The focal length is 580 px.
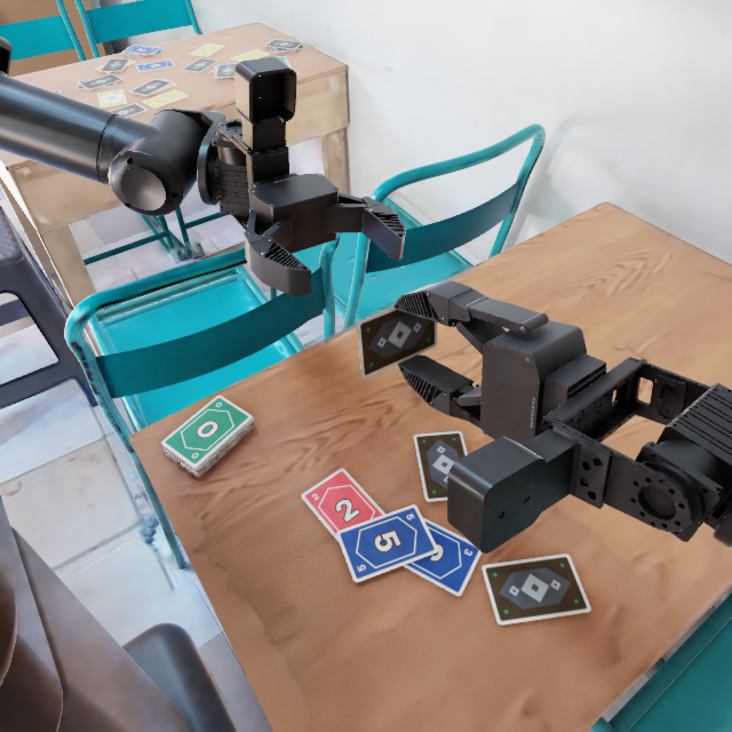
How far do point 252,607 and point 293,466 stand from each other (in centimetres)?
14.9

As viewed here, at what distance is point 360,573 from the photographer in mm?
520

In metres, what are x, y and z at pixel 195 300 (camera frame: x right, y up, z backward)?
(-0.362, 0.139, -1.220)

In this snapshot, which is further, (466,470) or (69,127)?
(69,127)

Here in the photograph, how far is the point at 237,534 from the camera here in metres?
0.55

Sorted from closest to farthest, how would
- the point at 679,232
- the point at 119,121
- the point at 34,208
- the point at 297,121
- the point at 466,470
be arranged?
the point at 466,470, the point at 119,121, the point at 679,232, the point at 34,208, the point at 297,121

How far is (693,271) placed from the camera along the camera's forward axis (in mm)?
832

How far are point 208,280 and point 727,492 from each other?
113.6 centimetres

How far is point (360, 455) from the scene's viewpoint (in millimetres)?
614

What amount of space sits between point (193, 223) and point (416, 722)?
1.83 metres

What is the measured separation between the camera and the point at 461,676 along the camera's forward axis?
0.46 meters

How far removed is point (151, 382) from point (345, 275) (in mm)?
586

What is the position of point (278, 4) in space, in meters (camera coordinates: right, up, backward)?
(-0.239, 0.988, -1.575)

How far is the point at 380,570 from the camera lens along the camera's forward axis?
522 millimetres

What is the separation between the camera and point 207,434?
0.61 meters

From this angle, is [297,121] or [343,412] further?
[297,121]

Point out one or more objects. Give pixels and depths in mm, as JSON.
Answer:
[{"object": "dark brown card", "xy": [541, 599], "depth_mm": 504}, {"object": "blue card", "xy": [359, 547], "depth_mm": 537}]

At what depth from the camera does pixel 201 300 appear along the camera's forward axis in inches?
48.07
